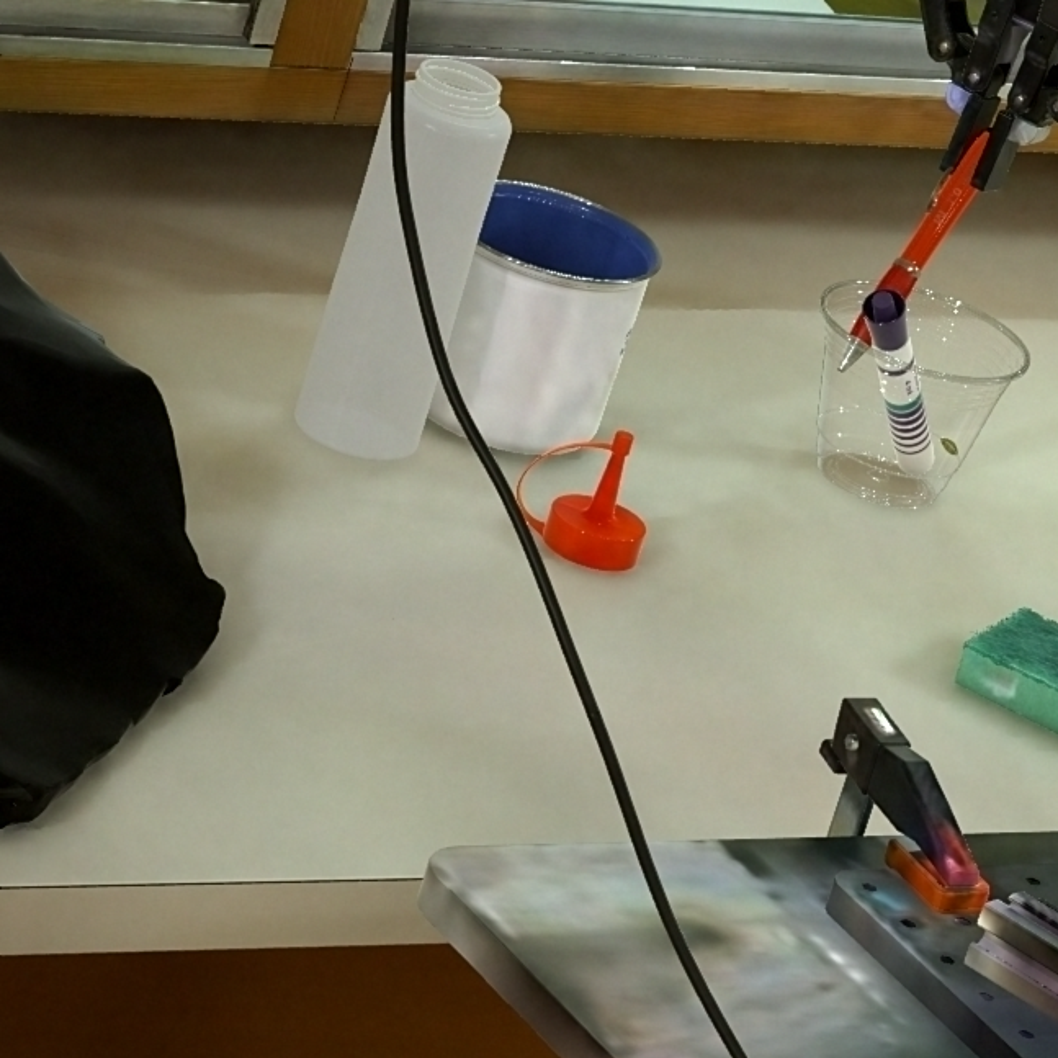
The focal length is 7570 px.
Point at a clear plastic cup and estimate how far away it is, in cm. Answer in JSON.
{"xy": [908, 455], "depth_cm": 327.1}
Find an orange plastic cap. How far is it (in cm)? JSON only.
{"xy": [584, 517], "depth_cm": 314.2}
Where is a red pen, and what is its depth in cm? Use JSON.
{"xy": [908, 262], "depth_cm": 329.9}
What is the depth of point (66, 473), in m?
2.94
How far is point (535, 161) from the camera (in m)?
3.54
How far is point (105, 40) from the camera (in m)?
3.20
